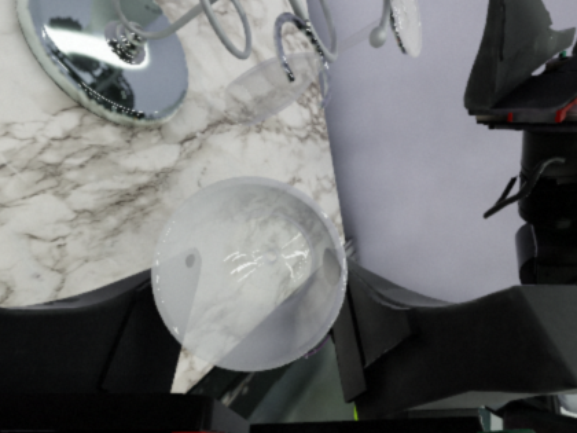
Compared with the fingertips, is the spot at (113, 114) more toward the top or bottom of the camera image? top
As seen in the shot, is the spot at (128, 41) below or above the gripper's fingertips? above
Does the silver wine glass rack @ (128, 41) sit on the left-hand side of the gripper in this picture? yes
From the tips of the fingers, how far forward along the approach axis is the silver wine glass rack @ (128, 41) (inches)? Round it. ~9 in
